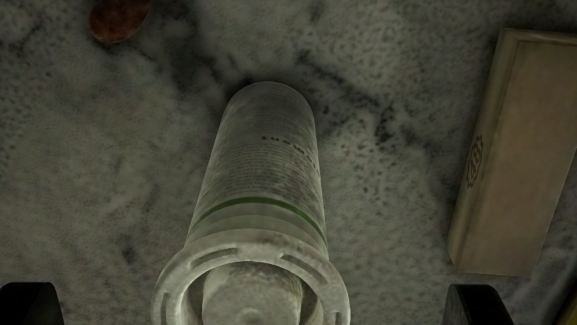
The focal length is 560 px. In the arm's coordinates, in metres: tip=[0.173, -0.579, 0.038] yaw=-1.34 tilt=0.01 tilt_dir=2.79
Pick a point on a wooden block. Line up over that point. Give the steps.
Wooden block: pixel (528, 147)
Spot straight below the gripper: (268, 120)
Error right in the image ≈ 0.074 m
Error up in the image ≈ -0.002 m
Image right, in the arm's axes = (cos(yaw), sin(yaw)) = (cos(-1.34), sin(-1.34)) = (0.229, -0.973)
Image up, in the arm's axes = (-sin(yaw), cos(yaw)) = (0.973, 0.229)
Move = error right × image right + error up × image up = 0.074 × (0.229, -0.973) + (-0.002) × (0.973, 0.229) = (0.015, -0.072) m
New position = tip + move = (0.173, -0.579) + (0.015, -0.072) = (0.188, -0.651) m
Length of the move = √(0.015² + (-0.072)²) = 0.074 m
Lined up before moving (within 0.02 m)? 0.074 ≥ 0.02, so no
